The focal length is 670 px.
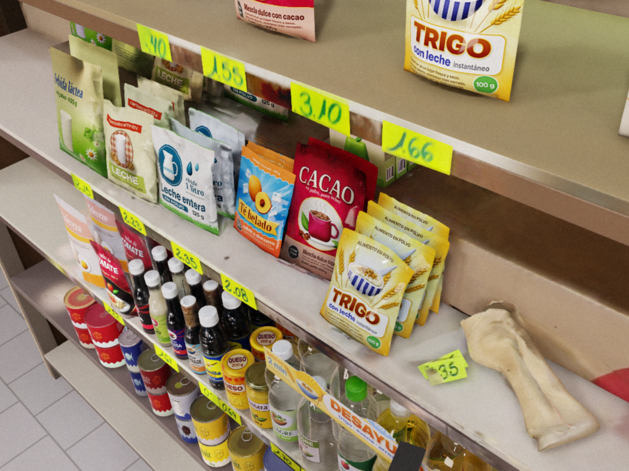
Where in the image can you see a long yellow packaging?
[368,428]

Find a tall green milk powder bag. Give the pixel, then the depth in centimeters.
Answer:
(74, 136), 111.9 centimeters

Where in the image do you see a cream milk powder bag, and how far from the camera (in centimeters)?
(138, 179), 104.3 centimeters

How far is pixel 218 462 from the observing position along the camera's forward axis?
56.52 inches

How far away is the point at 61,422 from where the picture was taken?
2.142m

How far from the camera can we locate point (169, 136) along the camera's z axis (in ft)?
3.163

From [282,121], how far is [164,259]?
0.391 meters

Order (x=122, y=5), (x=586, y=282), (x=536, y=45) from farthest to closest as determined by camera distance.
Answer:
(x=122, y=5)
(x=586, y=282)
(x=536, y=45)

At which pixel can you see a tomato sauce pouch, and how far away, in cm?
[115,282], 128.4 cm

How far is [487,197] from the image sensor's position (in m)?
0.826

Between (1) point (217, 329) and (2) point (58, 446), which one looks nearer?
(1) point (217, 329)

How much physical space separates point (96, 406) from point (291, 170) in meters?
1.424

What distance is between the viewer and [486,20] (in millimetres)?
519

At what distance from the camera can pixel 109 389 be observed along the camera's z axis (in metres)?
2.072

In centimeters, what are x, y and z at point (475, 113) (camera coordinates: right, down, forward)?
(13.0, -9.9, 54.3)

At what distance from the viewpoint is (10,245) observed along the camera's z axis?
1.957 metres

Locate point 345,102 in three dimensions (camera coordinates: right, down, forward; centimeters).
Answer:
(2.6, -11.5, 58.0)

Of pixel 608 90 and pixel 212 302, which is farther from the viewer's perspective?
pixel 212 302

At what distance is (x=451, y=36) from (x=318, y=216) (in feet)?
1.191

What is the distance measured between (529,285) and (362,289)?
7.23 inches

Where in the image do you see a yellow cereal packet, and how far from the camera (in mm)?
[360, 312], 774 mm

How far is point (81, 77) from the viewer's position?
3.525ft
